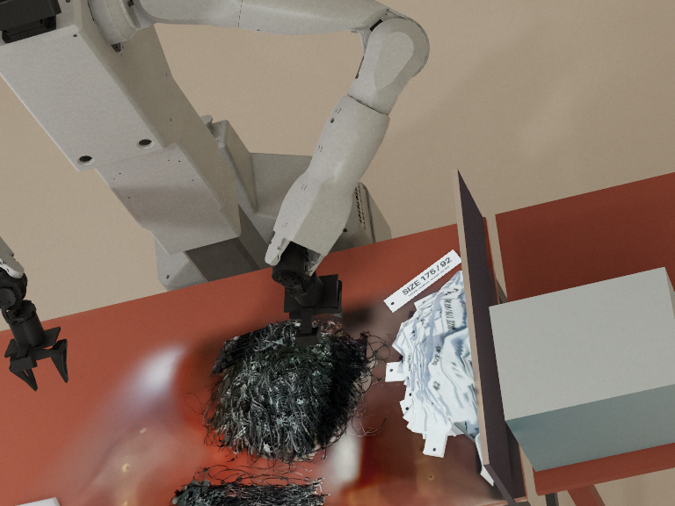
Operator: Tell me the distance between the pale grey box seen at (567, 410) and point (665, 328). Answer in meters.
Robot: about 0.22 metres
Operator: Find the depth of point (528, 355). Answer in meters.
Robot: about 4.11 metres
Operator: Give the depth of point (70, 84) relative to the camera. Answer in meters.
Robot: about 4.11 metres
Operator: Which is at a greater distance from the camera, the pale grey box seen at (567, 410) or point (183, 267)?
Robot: point (183, 267)
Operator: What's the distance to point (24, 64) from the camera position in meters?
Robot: about 4.04 metres
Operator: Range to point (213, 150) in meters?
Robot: about 4.65 metres
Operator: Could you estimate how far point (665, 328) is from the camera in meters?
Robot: about 4.05 metres
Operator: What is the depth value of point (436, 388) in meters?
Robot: about 4.35 metres
